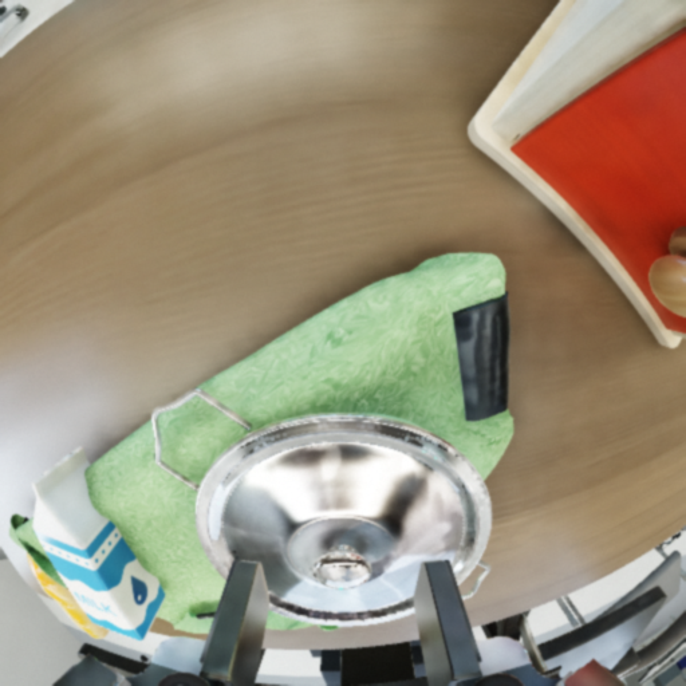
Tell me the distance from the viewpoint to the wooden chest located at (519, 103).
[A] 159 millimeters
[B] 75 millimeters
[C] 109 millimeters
B

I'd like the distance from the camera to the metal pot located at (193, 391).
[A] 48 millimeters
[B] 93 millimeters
B

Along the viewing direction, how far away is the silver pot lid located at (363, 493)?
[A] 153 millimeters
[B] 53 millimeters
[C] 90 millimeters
C

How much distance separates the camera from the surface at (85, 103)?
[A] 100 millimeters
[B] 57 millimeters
A

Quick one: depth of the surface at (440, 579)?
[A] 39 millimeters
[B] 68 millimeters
B

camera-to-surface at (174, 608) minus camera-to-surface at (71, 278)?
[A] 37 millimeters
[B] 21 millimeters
A

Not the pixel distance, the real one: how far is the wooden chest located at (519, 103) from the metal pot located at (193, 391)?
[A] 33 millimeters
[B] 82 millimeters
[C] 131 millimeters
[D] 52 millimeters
C

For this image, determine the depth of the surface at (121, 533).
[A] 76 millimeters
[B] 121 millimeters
B

